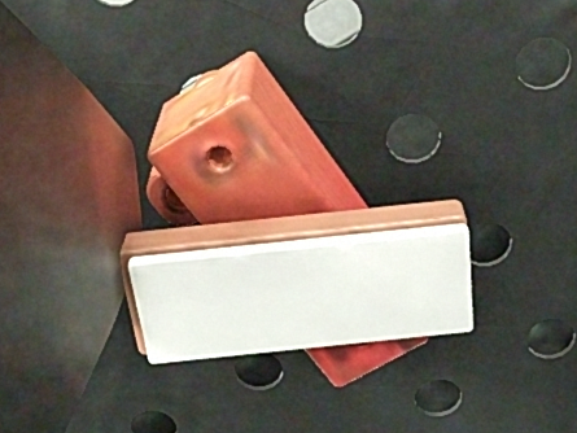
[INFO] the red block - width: 0.5 inches
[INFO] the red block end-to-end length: 1.3 inches
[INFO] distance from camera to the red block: 3.3 inches
